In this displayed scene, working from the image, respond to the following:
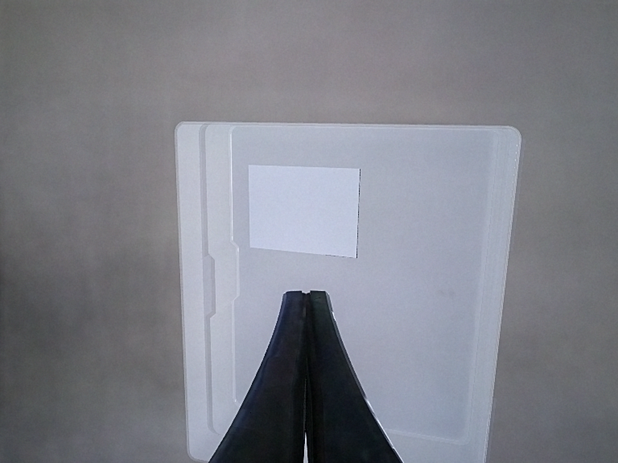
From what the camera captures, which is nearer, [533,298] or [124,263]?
[533,298]

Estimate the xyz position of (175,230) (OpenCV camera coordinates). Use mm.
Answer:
(-51, 0, 175)

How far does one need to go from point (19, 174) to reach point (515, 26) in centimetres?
18.9

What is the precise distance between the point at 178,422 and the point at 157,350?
0.032m

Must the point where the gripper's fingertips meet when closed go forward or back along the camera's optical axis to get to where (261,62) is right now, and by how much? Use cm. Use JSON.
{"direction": "forward", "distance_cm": 2.9}

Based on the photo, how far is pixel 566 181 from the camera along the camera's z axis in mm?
139

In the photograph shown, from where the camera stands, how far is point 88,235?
18.6cm

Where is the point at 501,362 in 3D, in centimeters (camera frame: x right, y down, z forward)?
(6.4, 4.4, 15.5)

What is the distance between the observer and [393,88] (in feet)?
0.480

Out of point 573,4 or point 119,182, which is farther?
point 119,182

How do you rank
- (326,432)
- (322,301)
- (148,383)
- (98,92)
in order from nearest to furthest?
(326,432) < (322,301) < (98,92) < (148,383)

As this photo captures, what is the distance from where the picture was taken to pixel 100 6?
16.5cm

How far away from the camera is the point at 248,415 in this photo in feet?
0.286

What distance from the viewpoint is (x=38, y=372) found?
207 mm

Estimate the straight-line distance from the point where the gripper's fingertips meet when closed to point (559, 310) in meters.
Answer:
0.083

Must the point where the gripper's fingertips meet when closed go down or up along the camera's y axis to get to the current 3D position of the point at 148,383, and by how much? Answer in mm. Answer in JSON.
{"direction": "down", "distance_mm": 41}

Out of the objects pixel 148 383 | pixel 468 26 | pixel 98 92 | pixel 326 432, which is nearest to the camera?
pixel 326 432

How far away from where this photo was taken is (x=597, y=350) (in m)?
0.146

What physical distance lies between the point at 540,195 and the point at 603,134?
24 millimetres

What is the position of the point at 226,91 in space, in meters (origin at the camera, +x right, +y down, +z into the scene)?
(-0.028, -0.048, 0.160)

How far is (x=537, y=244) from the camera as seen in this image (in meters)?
0.145

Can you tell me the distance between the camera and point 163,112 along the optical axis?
16.7 centimetres

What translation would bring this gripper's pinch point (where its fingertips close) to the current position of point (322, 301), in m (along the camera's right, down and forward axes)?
(0.004, -0.005, -0.011)

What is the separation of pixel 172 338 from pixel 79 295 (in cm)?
4.5

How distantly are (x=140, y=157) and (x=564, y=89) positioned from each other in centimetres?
14.3

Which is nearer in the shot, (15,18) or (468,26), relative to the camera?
(468,26)

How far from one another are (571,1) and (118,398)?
0.217 m
